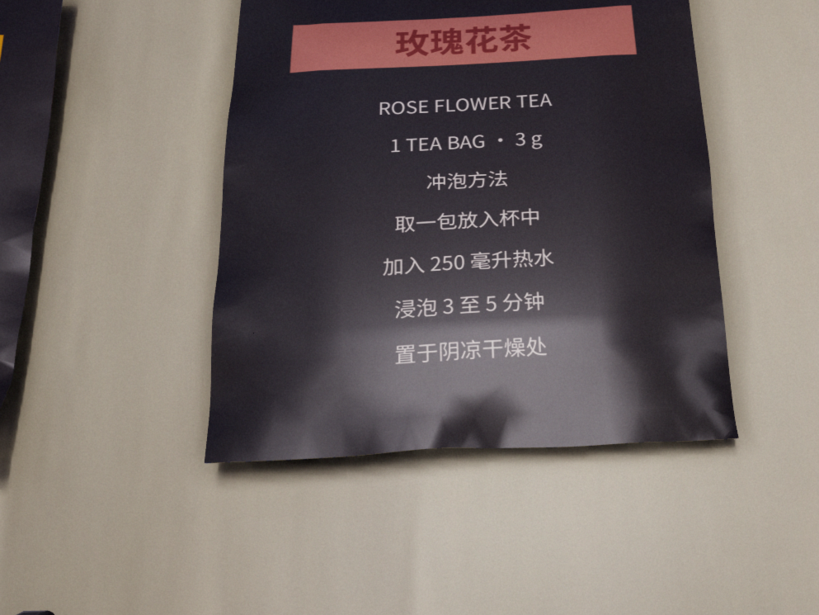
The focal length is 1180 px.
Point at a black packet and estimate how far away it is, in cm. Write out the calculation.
Position in the image: (448, 283)
Endpoints: (221, 218), (711, 193)
Size in the image = √((711 - 221)² + (218 - 193)²) = 491 px
True size ≈ 8.1 cm
Distance from the camera = focal length · true size / size in the image = 1180 · 8.1 / 491 = 19.5 cm
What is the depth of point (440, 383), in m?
0.181
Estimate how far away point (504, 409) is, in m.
0.180
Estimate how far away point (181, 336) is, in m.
0.192
